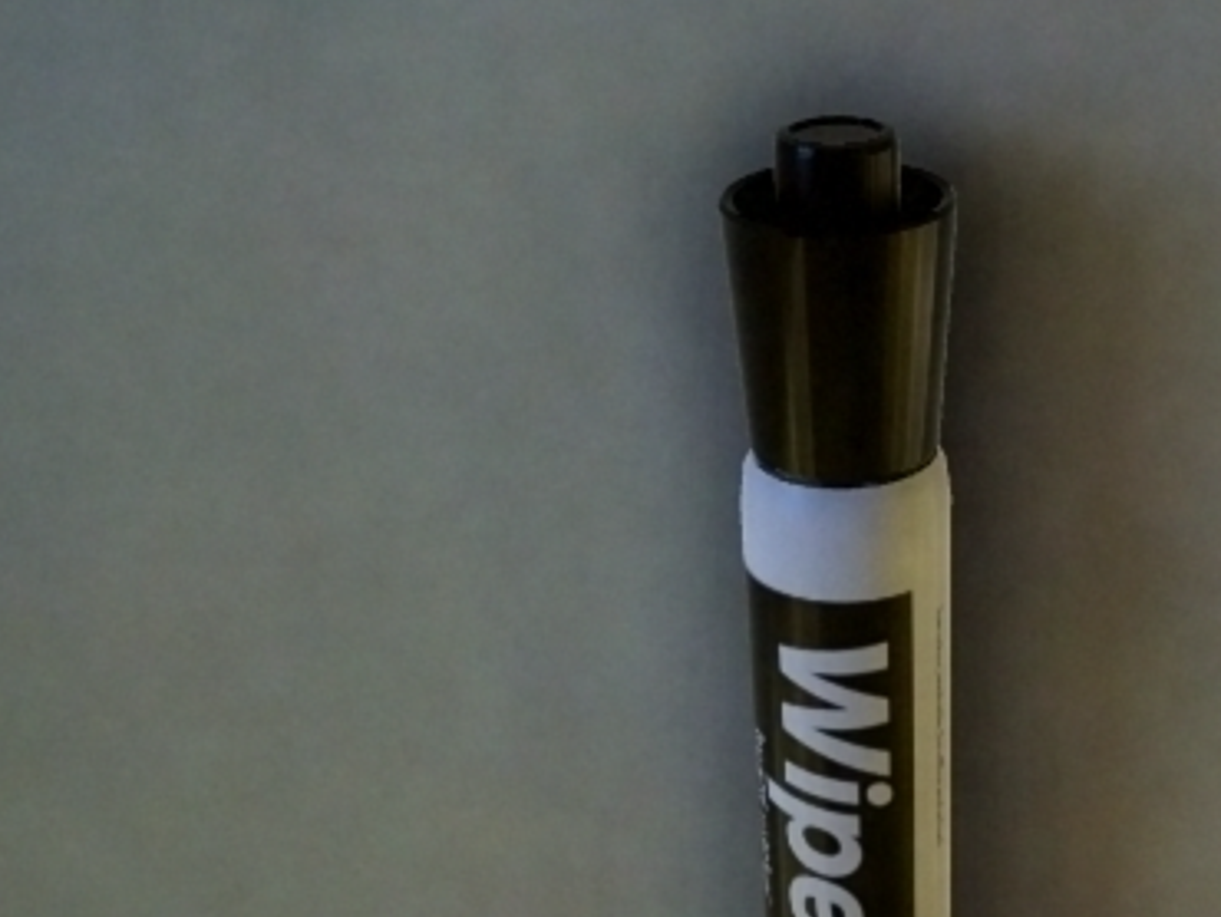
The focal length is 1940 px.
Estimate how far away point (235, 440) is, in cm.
17.8
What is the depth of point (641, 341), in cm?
17.5
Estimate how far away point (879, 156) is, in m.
0.153
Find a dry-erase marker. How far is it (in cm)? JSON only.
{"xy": [879, 648], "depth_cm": 16.9}
